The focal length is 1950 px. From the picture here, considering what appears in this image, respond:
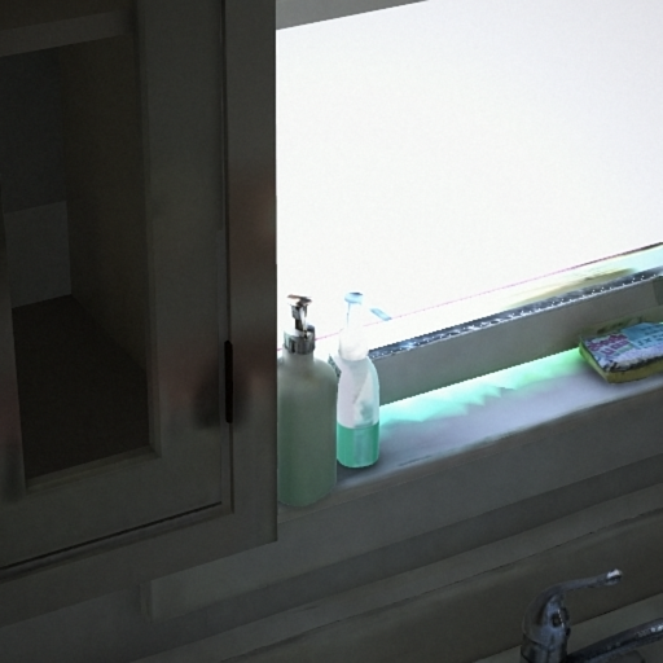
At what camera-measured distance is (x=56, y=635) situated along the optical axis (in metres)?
1.788

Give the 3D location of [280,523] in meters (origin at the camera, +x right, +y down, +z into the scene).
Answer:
(-0.048, 0.181, 1.833)

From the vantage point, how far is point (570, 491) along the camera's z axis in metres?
2.053

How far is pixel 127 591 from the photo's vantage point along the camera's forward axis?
1807 millimetres

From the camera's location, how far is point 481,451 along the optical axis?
1904 millimetres

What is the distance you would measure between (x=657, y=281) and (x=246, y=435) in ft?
2.794

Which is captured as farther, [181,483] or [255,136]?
[181,483]

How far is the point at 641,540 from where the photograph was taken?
2085mm

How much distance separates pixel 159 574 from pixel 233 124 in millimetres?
332

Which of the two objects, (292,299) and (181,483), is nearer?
(181,483)

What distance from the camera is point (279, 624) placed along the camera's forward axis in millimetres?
1918

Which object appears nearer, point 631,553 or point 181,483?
point 181,483

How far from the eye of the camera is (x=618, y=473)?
6.819ft

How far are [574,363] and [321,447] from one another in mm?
375

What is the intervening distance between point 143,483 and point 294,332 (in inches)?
17.08

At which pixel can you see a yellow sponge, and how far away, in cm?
[642,346], 202.6 cm

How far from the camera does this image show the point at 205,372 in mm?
1311

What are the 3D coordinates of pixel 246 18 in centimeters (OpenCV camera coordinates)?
(-5.2, -19.2, 120.1)

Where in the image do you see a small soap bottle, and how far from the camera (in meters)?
(347, 359), 1.817 meters
